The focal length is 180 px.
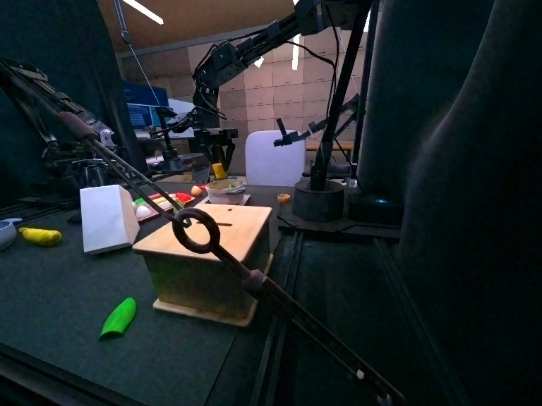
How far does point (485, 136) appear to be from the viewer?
0.150m

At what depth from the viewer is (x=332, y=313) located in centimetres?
25.4

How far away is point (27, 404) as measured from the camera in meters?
0.178

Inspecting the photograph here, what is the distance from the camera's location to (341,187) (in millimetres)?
444

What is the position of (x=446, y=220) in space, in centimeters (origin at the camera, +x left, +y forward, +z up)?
(-18.2, 18.9, -1.8)

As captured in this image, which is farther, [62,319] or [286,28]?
[286,28]

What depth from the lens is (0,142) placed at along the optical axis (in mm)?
668

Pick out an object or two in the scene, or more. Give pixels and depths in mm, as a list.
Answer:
- green leaf (116, 325): 238 mm
- yellow banana (43, 235): 422 mm

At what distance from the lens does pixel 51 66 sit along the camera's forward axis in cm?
73.7

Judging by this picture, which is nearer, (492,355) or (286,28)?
(492,355)

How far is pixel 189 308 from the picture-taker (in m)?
0.256

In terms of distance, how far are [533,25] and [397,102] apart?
38.3 centimetres

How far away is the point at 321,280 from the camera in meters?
0.310

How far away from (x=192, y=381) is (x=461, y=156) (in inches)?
13.85

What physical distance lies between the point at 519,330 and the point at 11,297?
2.054 feet

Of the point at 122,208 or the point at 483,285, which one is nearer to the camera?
the point at 483,285

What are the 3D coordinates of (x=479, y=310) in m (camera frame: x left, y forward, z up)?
(-0.174, 0.151, -0.090)

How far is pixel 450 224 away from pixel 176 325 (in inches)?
13.61
